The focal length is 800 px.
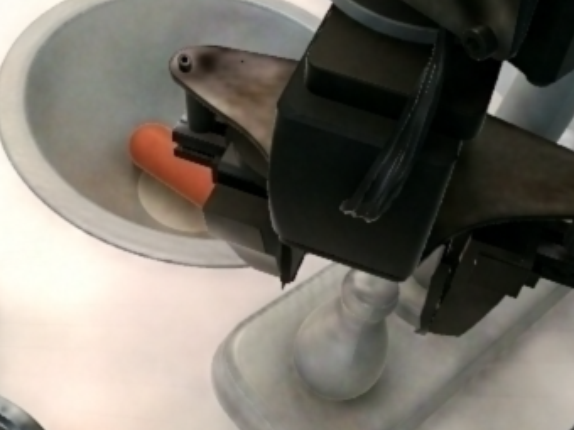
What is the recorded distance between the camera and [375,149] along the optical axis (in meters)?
0.118

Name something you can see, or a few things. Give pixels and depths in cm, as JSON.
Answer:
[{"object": "tap handle", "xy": [330, 334], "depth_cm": 22.6}]

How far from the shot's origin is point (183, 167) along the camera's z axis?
352 millimetres

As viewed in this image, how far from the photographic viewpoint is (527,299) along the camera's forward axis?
0.281 m

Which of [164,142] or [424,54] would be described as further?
[164,142]

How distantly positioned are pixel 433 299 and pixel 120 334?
0.114 metres

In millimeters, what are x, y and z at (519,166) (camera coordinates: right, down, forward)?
(48, -10, 161)

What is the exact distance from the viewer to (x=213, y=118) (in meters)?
0.185

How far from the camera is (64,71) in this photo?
1.147 feet

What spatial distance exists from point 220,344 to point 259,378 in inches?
0.89

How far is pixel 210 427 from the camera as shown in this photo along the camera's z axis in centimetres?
24.6

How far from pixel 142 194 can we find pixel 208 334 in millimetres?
121

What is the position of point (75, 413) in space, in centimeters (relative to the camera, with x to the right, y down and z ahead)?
(-6.2, 5.8, 24.1)

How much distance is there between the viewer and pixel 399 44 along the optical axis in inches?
4.79

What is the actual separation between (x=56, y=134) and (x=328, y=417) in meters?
0.178

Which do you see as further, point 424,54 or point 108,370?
point 108,370

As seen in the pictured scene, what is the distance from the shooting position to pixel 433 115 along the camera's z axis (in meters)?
0.112

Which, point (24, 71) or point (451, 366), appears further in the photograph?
point (24, 71)
